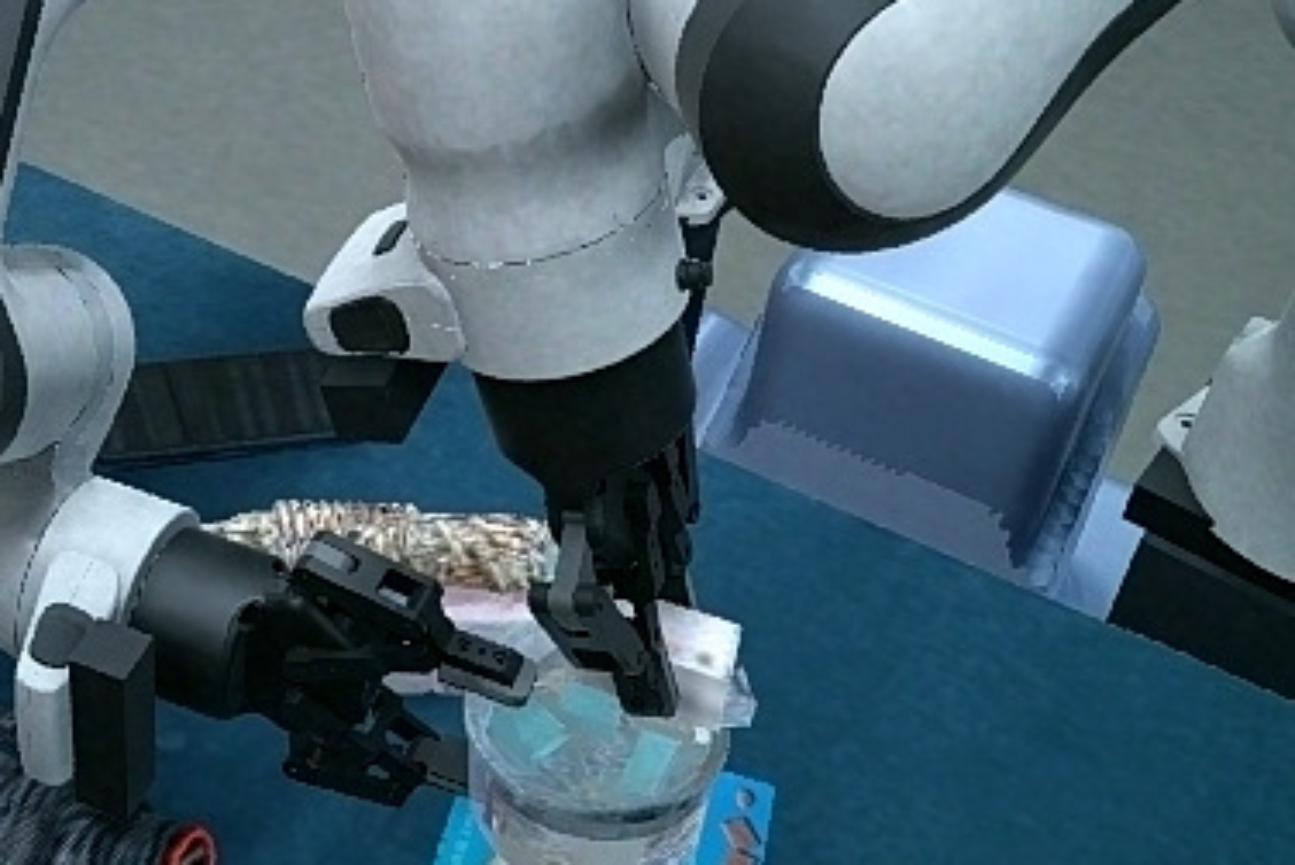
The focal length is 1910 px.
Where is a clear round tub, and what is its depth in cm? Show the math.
Location: (542, 849)
Opposite edges: (471, 811), (695, 849)
Size in pixels = sqrt((695 - 471)^2 + (849 - 811)^2) = 227 px
Physical size: about 9.2 cm
Distance from the camera = focal length * physical size / size in pixels = 1910 * 9.2 / 227 = 77.4 cm
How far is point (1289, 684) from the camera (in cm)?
108.4
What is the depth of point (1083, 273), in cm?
125.5
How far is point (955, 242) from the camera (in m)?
1.274
